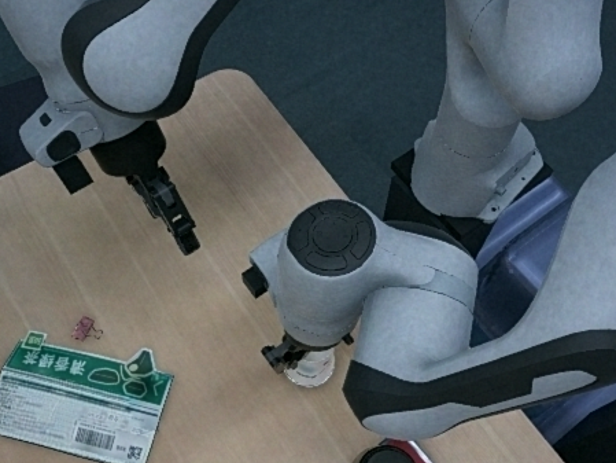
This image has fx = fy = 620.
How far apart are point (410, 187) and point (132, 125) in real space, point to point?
Roughly 0.526 metres
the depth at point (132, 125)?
Roughly 0.612 metres
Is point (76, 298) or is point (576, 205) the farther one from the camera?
Point (76, 298)
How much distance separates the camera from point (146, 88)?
Roughly 0.475 metres
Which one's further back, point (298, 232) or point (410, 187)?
Point (410, 187)
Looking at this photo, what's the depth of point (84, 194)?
Roughly 1.016 metres
